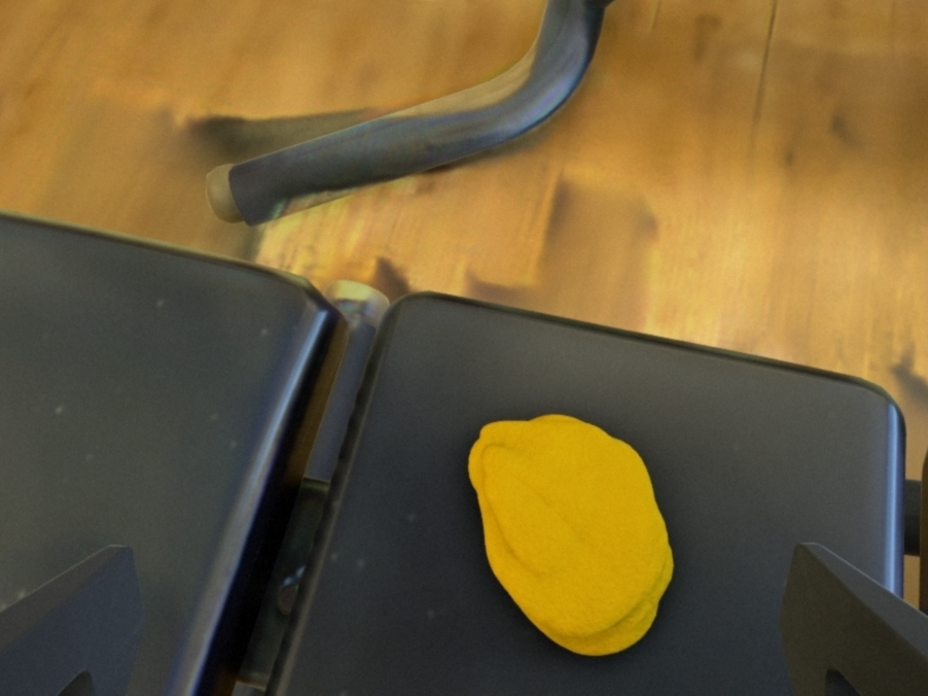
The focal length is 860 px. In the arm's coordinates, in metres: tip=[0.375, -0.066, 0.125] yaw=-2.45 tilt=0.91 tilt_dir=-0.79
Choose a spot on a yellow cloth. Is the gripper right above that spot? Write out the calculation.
Yellow cloth: at (563, 482)
Going straight down, the gripper lands at: (538, 668)
Error right in the picture: about 0.010 m
Error up in the picture: about 0.058 m
Picture right, in the arm's axes = (cos(yaw), sin(yaw)) = (cos(-2.45), sin(-2.45)) = (-0.770, -0.638)
Picture up, in the arm's axes = (-sin(yaw), cos(yaw)) = (0.638, -0.770)
Move = error right * picture right + error up * picture up = 0.010 * (-0.770, -0.638) + 0.058 * (0.638, -0.770) = (0.029, -0.051) m
New position = tip + move = (0.375, -0.066) + (0.029, -0.051) = (0.404, -0.117) m
Length of the move = sqrt(0.029^2 + (-0.051)^2) = 0.059 m
Lined up (within 0.02 m)? 0.059 >= 0.02, so no
